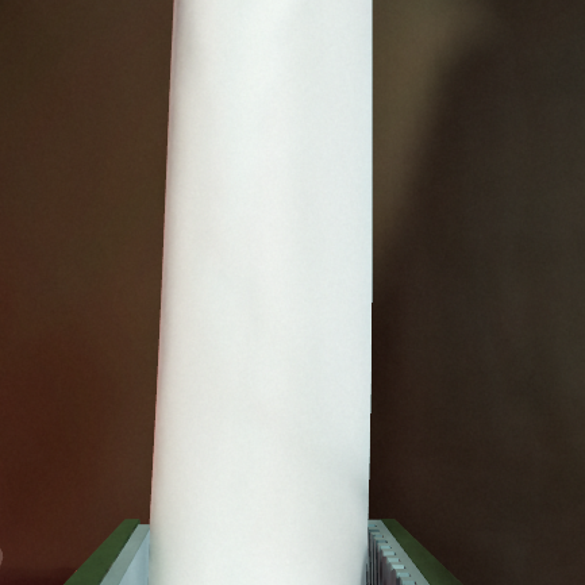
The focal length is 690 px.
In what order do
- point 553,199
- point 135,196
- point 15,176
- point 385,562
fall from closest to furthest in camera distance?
1. point 385,562
2. point 553,199
3. point 135,196
4. point 15,176

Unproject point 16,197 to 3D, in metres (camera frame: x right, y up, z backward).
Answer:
(-0.112, 0.038, -0.272)

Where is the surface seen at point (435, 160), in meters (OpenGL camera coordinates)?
(0.040, 0.037, -0.195)

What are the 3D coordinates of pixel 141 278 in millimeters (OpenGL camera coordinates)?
(-52, 5, -235)

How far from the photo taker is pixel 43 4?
278 millimetres

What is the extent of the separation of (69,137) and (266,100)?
147 mm

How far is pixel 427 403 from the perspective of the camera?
18.4cm

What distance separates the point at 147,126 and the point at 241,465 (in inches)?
5.92

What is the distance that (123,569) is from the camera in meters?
0.119

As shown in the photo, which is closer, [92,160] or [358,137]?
[358,137]

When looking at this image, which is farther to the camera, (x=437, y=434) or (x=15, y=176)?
(x=15, y=176)

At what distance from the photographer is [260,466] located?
5.17 inches

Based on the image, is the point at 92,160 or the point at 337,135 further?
the point at 92,160

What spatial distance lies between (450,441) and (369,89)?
0.297 ft

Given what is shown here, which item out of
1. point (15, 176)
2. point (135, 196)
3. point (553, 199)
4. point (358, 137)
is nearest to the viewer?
point (358, 137)

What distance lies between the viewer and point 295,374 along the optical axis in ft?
0.441

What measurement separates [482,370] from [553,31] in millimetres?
95

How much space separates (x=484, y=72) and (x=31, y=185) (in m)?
0.175

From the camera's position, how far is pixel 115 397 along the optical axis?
0.234 m

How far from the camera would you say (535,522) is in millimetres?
169

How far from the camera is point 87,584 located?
0.359ft

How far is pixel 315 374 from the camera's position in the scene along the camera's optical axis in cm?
13.6

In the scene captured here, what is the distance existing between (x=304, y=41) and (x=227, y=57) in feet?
0.054
